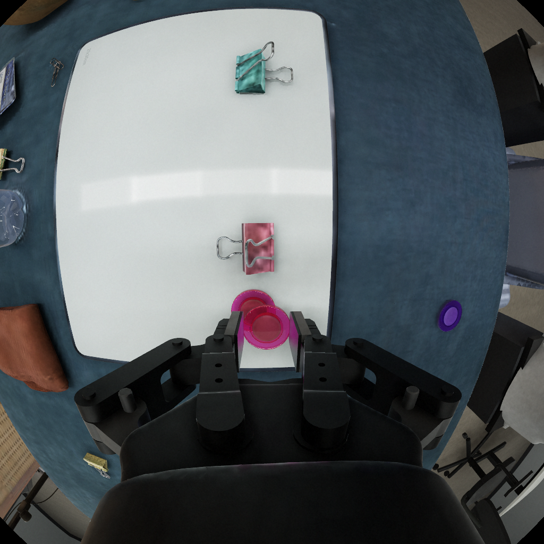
What's the distance from my viewpoint to the yellow binder clip near (101, 461)?
[A] 208mm
[B] 450mm
-> [A]
What's the distance from my viewpoint to the teal binder clip near (253, 61)?
[A] 598mm
[B] 129mm
[C] 278mm
-> [B]
What's the distance from my viewpoint to the pink binder clip near (254, 238)?
[A] 154mm
[B] 325mm
-> [A]
What's the distance from my viewpoint to the brown cloth near (27, 360)?
[A] 92mm
[B] 150mm
-> [B]
